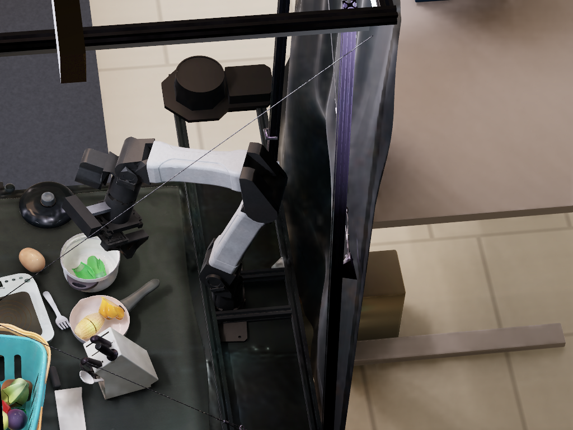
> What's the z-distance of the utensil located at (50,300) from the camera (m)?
4.54 m
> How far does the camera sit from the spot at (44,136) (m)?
5.79 m
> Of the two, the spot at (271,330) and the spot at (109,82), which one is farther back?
the spot at (109,82)
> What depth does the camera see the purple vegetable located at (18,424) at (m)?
4.30 m
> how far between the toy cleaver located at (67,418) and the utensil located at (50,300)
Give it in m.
0.27 m
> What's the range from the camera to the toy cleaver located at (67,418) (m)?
4.38 m
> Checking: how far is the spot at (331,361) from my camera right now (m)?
4.02 m
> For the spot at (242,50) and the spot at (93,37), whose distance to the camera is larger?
the spot at (242,50)
